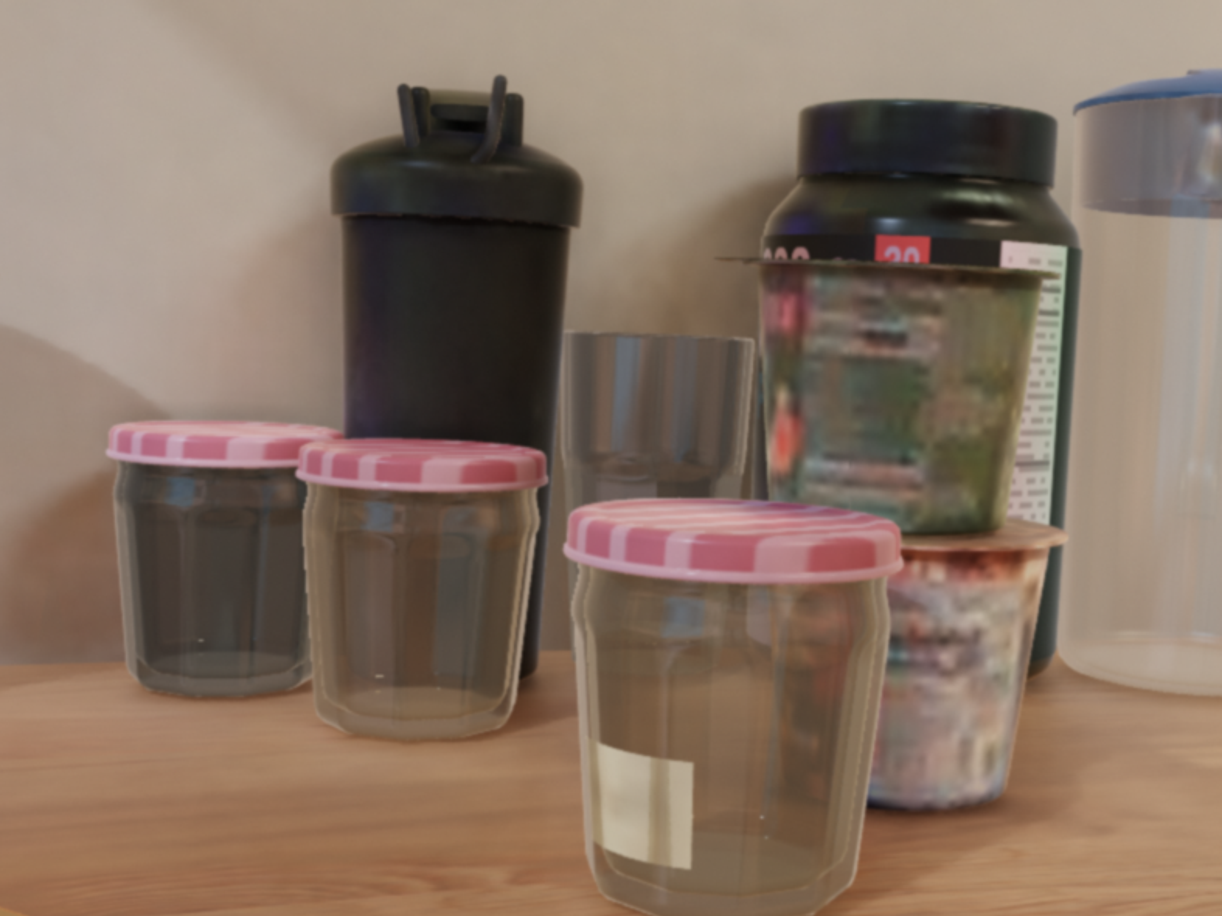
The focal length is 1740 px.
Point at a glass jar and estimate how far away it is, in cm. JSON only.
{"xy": [410, 573], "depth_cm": 55.8}
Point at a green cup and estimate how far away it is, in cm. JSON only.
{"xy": [918, 401], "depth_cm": 49.7}
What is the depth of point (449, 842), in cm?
46.8
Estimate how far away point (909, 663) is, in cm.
50.4
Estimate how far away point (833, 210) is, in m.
0.673
